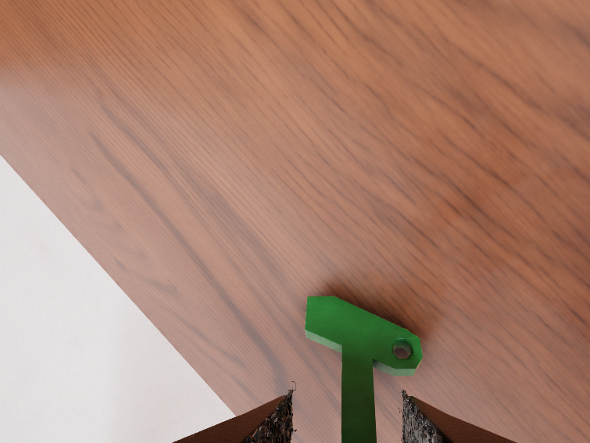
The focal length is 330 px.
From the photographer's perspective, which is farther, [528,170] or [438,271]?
[438,271]

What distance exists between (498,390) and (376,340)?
61mm

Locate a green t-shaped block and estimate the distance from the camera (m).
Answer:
(348,322), 0.160 m

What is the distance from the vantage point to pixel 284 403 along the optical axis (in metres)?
0.113

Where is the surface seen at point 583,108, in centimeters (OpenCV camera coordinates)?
(8.9, -3.5, 8.9)

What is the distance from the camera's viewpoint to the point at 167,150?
8.19 inches

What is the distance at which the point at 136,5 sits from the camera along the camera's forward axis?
0.590 feet

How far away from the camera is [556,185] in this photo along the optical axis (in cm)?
10.0

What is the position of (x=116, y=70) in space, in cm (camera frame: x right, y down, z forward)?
(-9.6, -8.4, 20.7)

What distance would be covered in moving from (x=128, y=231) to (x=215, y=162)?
11.5 centimetres

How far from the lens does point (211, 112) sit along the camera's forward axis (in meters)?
0.178

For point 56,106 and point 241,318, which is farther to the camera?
point 56,106

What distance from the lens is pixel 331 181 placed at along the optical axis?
0.152 metres

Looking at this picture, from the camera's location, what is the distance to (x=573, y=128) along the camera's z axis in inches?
3.64

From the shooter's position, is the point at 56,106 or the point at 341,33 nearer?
the point at 341,33

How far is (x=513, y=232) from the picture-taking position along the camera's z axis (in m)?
0.113

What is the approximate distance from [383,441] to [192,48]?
0.795 ft
